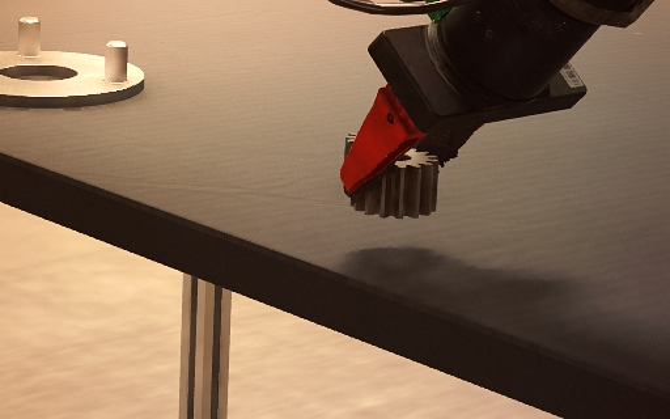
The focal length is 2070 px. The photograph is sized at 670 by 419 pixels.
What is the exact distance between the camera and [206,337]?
2.276m

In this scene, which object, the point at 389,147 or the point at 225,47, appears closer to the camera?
the point at 389,147

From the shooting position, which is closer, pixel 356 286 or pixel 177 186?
pixel 356 286

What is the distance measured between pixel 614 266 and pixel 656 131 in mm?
301

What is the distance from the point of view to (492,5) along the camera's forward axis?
3.024 feet

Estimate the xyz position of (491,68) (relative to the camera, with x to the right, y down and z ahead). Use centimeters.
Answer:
(7.1, -6.3, 93.4)

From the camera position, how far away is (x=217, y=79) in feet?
4.578

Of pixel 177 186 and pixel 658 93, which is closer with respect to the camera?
pixel 177 186

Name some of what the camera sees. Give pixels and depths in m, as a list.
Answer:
- silver carrier plate [115,83]: 1.330 m

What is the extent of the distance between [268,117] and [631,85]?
0.287 meters

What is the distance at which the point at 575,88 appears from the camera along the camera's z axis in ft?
3.250

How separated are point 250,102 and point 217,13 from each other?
0.305m

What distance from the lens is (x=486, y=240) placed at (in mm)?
1060

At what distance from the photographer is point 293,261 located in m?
1.016

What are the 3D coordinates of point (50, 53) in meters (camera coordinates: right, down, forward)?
(-0.194, -0.107, 1.412)

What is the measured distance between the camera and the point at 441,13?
3.161 feet

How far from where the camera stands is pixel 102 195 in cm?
111.9

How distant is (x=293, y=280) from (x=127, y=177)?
165mm
